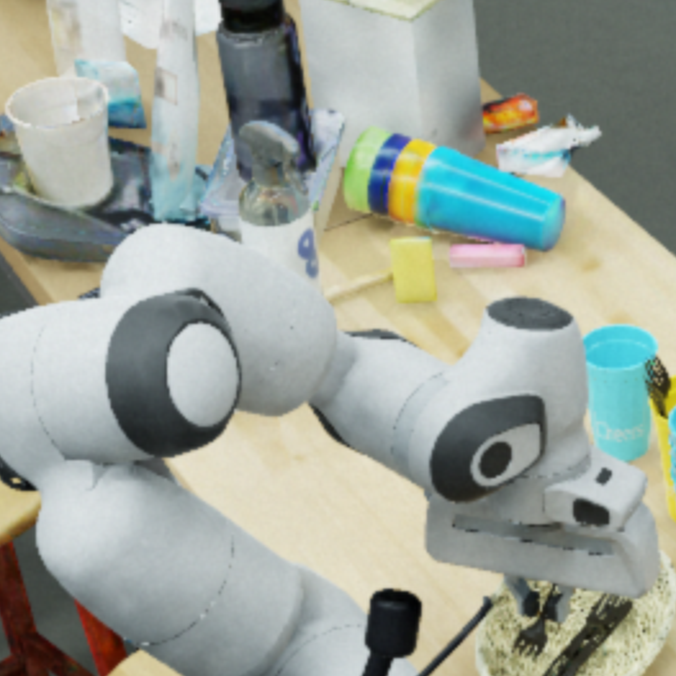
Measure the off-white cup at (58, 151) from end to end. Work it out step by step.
Actual size ≈ 14.4 cm
Opposite edges: (55, 77), (61, 205)
Size in the image = √((61 - 55)² + (205 - 77)²) = 128 px
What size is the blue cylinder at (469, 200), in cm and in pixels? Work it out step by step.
Actual size ≈ 16.3 cm
Opposite edges: (416, 182), (562, 231)
Size in the image = √((562 - 416)² + (231 - 182)²) = 154 px
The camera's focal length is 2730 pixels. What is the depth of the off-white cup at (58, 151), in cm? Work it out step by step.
Depth = focal length · actual size / size in the image = 2730 · 14.4 / 128 = 307.1 cm
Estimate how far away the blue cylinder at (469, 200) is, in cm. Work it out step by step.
Depth = focal length · actual size / size in the image = 2730 · 16.3 / 154 = 289.0 cm
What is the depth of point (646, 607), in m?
2.417
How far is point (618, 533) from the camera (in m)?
2.215
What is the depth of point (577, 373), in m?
2.159
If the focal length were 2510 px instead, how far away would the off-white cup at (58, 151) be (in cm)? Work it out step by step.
Depth = focal length · actual size / size in the image = 2510 · 14.4 / 128 = 282.4 cm
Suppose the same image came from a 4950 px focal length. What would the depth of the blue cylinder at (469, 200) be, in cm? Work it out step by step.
Depth = focal length · actual size / size in the image = 4950 · 16.3 / 154 = 523.9 cm
